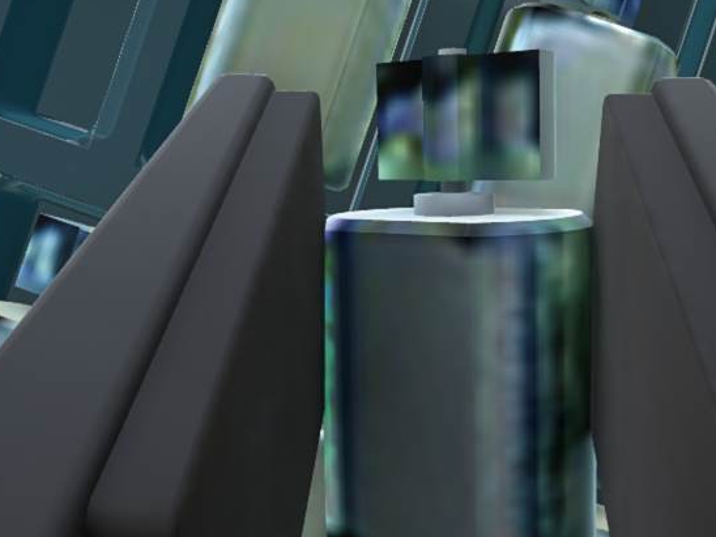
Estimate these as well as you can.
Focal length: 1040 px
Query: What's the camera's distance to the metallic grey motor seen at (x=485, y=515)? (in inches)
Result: Approximately 2.7 inches.
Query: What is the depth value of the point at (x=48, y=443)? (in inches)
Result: About 1.4 inches.
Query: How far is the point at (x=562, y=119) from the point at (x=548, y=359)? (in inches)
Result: Approximately 1.8 inches.
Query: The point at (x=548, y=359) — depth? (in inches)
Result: Around 2.7 inches.
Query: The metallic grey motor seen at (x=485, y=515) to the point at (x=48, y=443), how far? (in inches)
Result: approx 1.5 inches
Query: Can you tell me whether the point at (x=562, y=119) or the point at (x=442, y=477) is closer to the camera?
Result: The closer one is the point at (x=442, y=477).
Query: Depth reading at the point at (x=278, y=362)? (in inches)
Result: Looks like 2.1 inches.
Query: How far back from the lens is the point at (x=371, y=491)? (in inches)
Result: Depth: 2.9 inches.
